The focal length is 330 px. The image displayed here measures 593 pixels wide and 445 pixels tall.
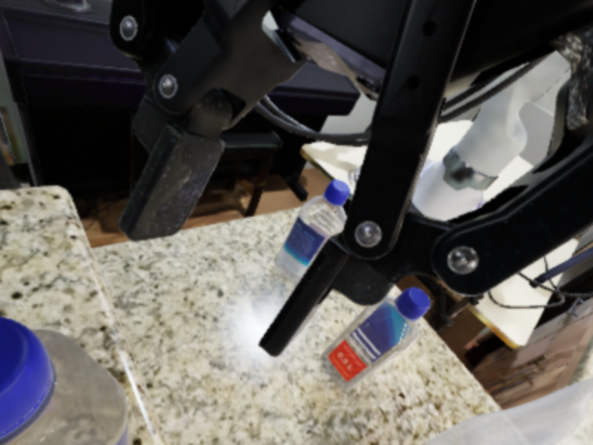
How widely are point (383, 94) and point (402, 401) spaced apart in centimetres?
48.6

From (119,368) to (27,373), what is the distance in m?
0.195

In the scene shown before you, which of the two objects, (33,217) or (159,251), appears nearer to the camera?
(33,217)

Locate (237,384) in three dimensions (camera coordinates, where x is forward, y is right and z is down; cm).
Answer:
(37.8, -7.1, 20.0)

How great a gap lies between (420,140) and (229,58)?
50 mm

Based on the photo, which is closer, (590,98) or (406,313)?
(590,98)

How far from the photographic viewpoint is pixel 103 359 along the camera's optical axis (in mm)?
248

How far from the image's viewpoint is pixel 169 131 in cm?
9.1

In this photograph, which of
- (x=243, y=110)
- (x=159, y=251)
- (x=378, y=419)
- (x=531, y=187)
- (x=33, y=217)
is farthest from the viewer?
(x=159, y=251)

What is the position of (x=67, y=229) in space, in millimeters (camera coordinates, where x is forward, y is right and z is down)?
(320, -223, 10)

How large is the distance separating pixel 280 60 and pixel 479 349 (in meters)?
1.917

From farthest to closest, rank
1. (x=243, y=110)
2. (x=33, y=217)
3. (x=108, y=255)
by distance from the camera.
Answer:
(x=108, y=255)
(x=33, y=217)
(x=243, y=110)

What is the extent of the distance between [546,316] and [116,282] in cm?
165.5

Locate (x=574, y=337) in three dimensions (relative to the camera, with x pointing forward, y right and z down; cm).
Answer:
(94.4, 83.9, 35.5)

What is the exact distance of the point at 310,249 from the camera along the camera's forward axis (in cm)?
46.7

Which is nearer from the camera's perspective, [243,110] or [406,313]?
[243,110]

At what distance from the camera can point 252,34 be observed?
0.267 ft

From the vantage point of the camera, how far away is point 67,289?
0.910 feet

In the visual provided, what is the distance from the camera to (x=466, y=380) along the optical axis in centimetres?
50.5

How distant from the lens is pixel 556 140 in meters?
0.078

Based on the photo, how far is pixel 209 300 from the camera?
0.447m

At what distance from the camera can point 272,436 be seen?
34.9 cm
